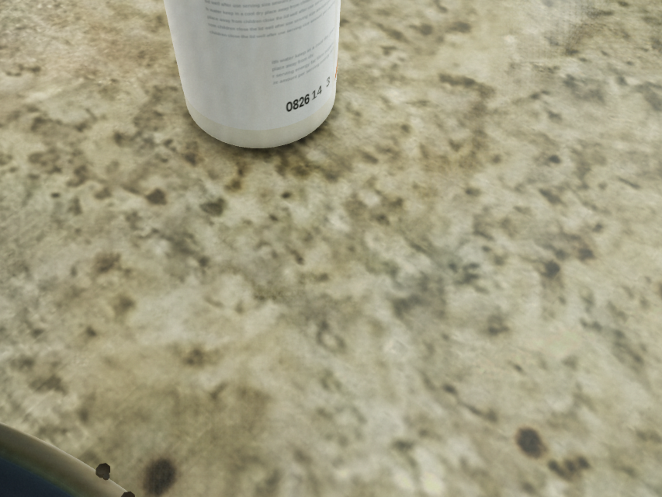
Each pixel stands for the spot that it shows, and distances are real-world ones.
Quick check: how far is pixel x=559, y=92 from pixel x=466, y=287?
0.088 metres
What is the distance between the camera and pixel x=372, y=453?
0.152 metres
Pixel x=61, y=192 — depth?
0.192 metres
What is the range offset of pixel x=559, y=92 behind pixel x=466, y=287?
0.044 metres
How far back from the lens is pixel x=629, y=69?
0.229 metres
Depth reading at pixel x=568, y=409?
0.160 metres
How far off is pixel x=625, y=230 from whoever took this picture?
0.190 metres
